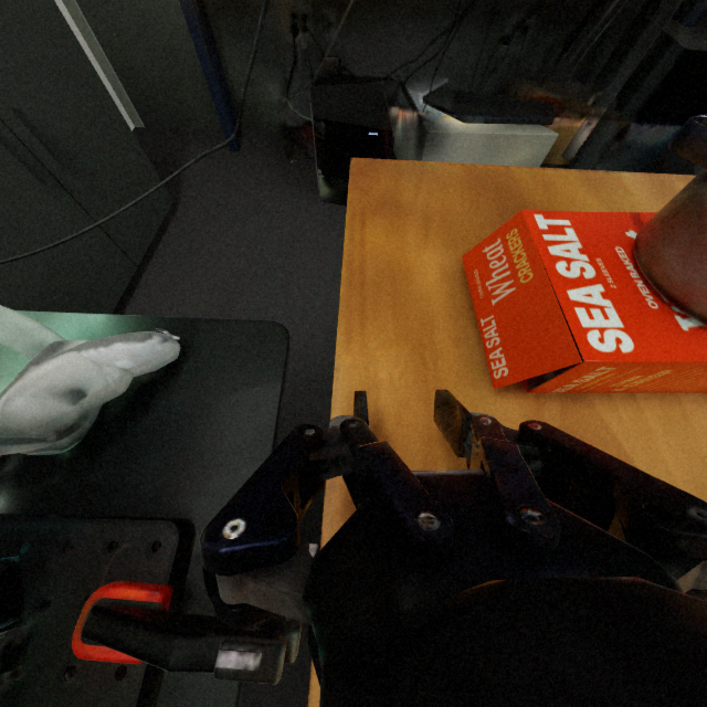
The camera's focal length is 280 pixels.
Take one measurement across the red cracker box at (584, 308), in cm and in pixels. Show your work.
Real size ≈ 14.3 cm
Opposite edges: (584, 212), (584, 392)
Size in the image = 392 − 212 = 180 px
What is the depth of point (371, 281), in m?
0.261
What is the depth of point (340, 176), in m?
1.358
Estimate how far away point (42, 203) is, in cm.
83.8
